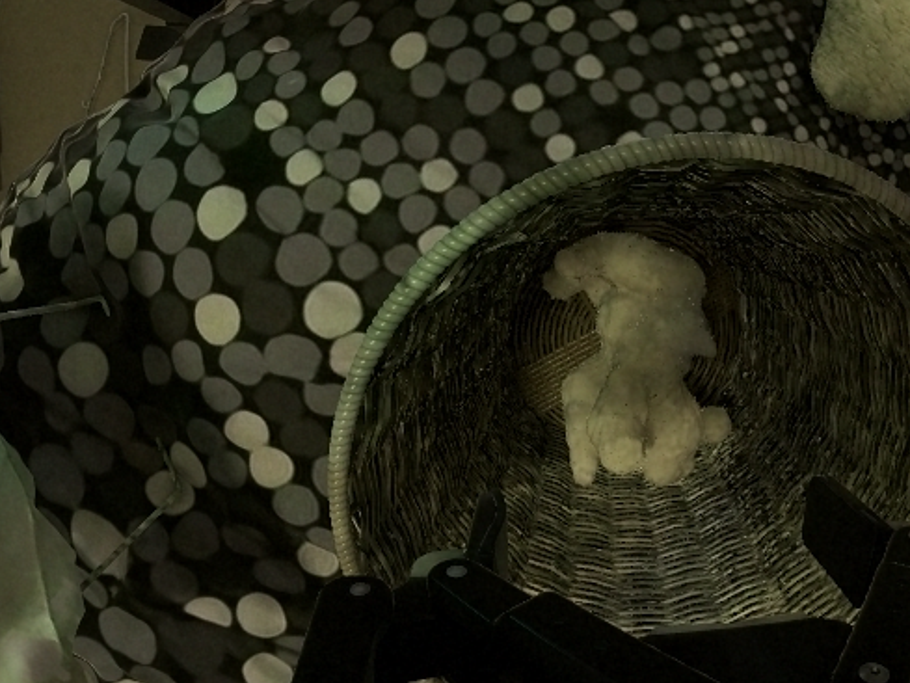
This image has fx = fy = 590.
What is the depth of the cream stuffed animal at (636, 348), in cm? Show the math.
Real size ≈ 17.2 cm
Edge pixels: (619, 232), (657, 485)
Size in pixels = √((657 − 619)² + (485 − 232)²) = 256 px
Depth = focal length × real size ÷ size in pixels = 590 × 17.2 ÷ 256 = 39.6 cm
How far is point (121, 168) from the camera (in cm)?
38.3
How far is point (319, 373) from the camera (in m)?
0.432
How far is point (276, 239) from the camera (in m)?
0.403
